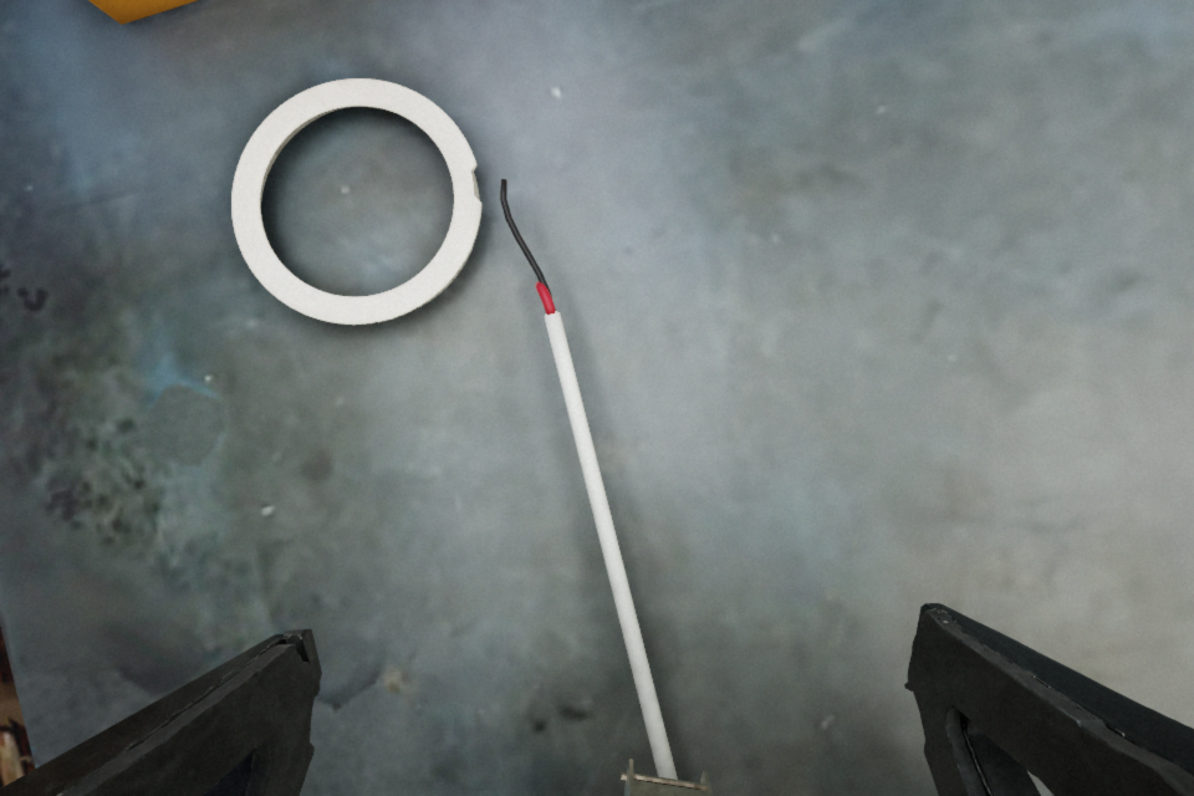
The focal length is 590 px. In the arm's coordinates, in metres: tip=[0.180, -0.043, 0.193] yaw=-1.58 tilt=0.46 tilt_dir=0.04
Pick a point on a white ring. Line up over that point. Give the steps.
White ring: pixel (253, 184)
Where the gripper would land: (627, 523)
Gap right in the image ≈ -0.124 m
Gap up in the image ≈ 0.121 m
Image right, in the arm's axes = (cos(yaw), sin(yaw)) = (cos(-1.58), sin(-1.58)) = (-0.009, -1.000)
Image up, in the arm's axes = (-sin(yaw), cos(yaw)) = (1.000, -0.009)
Move = gap right × image right + gap up × image up = -0.124 × (-0.009, -1.000) + 0.121 × (1.000, -0.009) = (0.122, 0.123) m
Target = tip + move = (0.180, -0.043) + (0.122, 0.123) = (0.302, 0.080) m
Distance to move = √(0.122² + 0.123²) = 0.173 m
Lined up already (within 0.02 m)? 0.173 ≥ 0.02, so no
